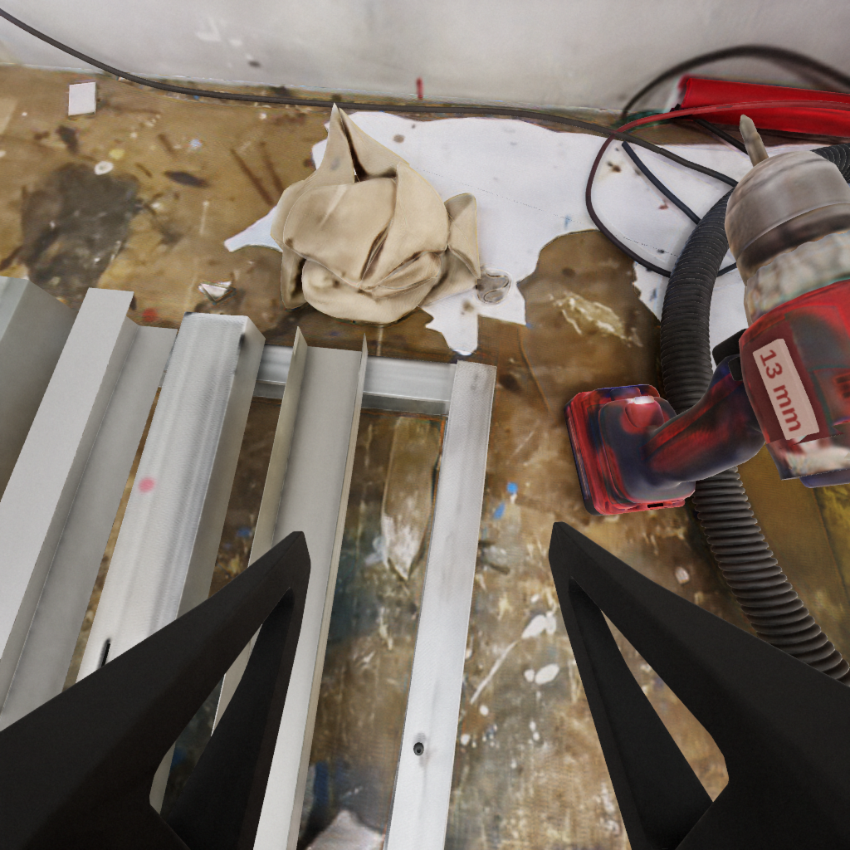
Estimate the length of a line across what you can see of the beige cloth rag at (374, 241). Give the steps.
Actual span ≈ 18.8 cm
Edges: (284, 190), (461, 291)
Span in the image = √((461 − 284)² + (291 − 190)²) = 204 px
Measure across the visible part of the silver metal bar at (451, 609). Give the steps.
Actual span ≈ 3.6 cm
Edges: (420, 604), (469, 612)
Span in the image = √((469 − 420)² + (612 − 604)²) = 50 px
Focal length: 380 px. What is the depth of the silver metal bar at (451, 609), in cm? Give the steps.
Distance from the camera = focal length × actual span / span in the image = 380 × 3.6 / 50 = 27.4 cm
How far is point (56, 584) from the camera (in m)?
0.273
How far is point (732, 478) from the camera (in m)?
0.317
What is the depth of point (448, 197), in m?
0.445
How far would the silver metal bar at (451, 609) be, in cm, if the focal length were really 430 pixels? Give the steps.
Distance from the camera = focal length × actual span / span in the image = 430 × 3.6 / 50 = 31.0 cm
